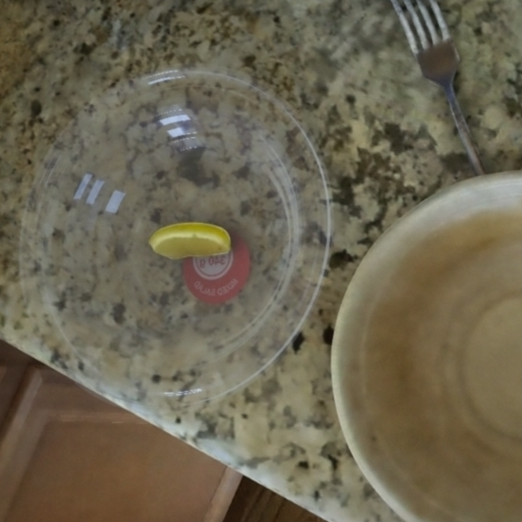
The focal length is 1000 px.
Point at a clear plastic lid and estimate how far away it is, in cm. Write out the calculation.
Location: (218, 152)
Endpoints: (96, 397), (256, 79)
Size in the image = √((256 − 96)² + (397 − 79)²) = 356 px
Physical size ≈ 22.7 cm
Depth = focal length × physical size / size in the image = 1000 × 22.7 / 356 = 63.8 cm
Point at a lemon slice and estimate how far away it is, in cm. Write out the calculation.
Location: (180, 239)
Endpoints: (150, 244), (229, 236)
Size in the image = √((229 − 150)² + (244 − 236)²) = 79 px
Physical size ≈ 5.5 cm
Depth = focal length × physical size / size in the image = 1000 × 5.5 / 79 = 69.6 cm
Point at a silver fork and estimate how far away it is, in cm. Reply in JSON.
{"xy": [440, 56], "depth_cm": 62.7}
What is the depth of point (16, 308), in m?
0.71
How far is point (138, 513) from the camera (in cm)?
127.3
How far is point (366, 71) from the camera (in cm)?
64.5
